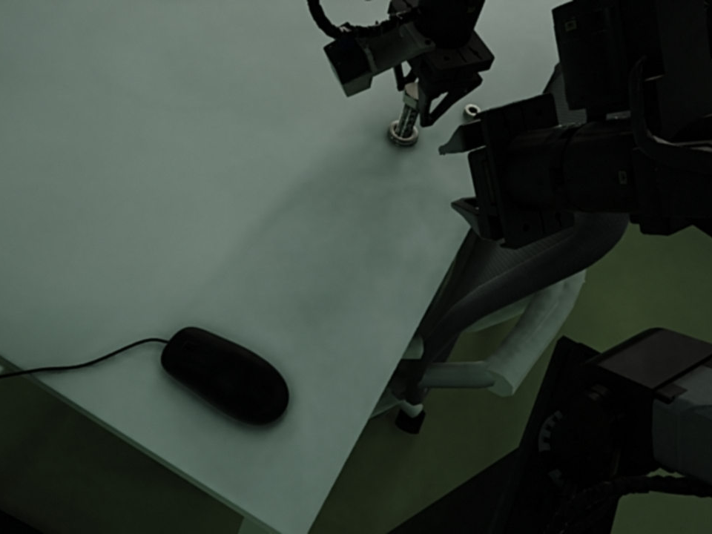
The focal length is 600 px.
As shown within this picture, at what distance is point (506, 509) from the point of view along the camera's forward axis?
1.543 feet

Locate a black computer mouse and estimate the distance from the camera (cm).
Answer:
[222,368], 46.5 cm

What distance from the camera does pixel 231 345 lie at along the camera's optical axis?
0.480 m

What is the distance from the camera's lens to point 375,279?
0.578 meters

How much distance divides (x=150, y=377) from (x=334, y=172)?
28.5cm

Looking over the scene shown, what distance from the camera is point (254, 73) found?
2.286 feet

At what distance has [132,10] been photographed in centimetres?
71.7

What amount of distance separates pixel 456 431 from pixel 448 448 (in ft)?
0.141

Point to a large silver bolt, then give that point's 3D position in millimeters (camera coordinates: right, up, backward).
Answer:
(405, 126), at (54, 155, -663)

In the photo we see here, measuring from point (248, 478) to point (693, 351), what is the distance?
32.4 centimetres

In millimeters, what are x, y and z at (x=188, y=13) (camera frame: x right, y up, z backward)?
(-207, 312, -732)

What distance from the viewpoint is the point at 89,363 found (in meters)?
0.479

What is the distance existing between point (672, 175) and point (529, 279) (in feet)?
0.719

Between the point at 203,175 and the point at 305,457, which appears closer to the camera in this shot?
the point at 305,457

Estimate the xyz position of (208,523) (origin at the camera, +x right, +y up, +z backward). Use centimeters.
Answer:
(-27.5, -47.6, -110.4)

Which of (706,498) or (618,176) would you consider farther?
(706,498)

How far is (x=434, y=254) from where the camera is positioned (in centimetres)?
60.6

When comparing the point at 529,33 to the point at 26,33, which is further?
the point at 529,33

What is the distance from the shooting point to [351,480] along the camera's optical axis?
1.195 meters
